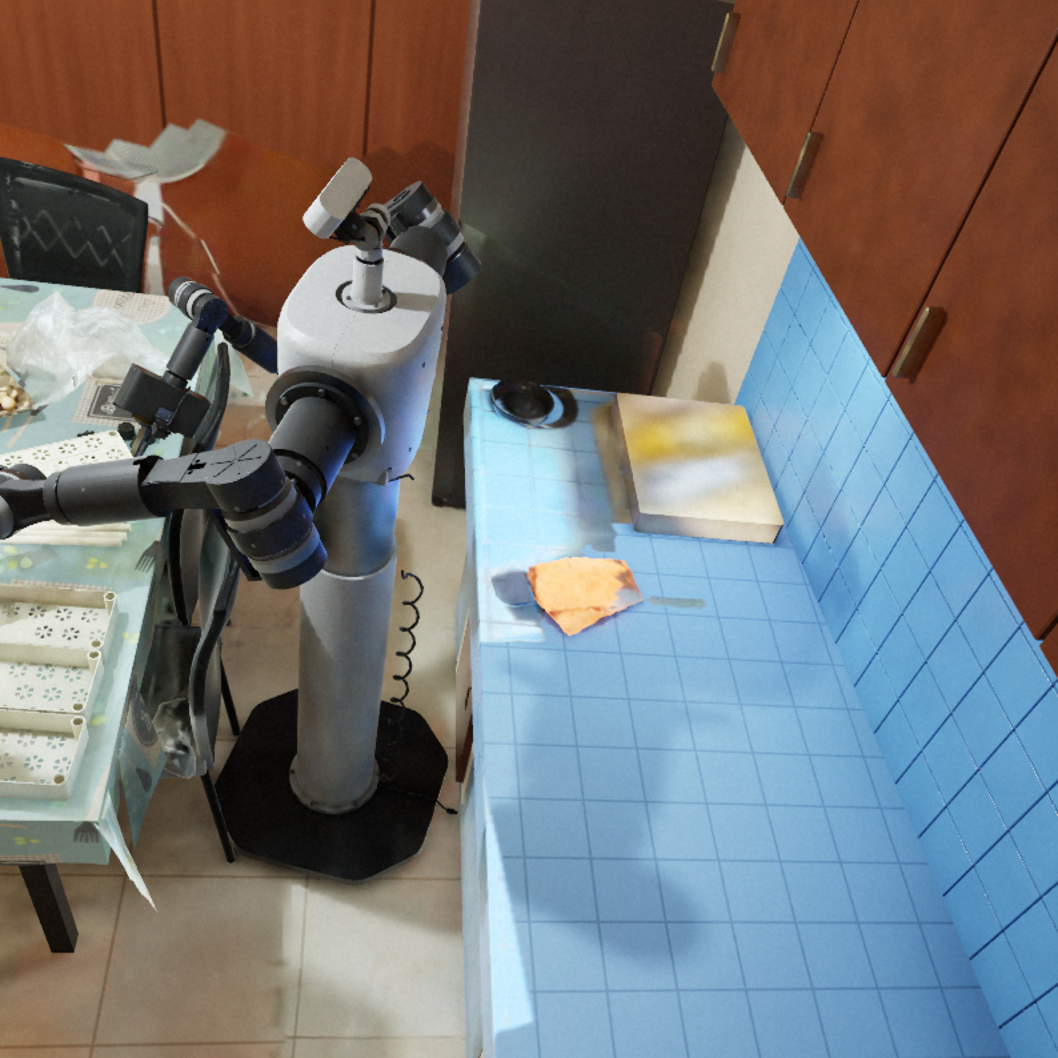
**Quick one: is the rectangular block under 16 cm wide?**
No

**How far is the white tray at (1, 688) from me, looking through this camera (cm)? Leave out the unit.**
175

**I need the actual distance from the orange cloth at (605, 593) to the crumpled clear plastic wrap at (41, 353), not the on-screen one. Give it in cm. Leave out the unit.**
129

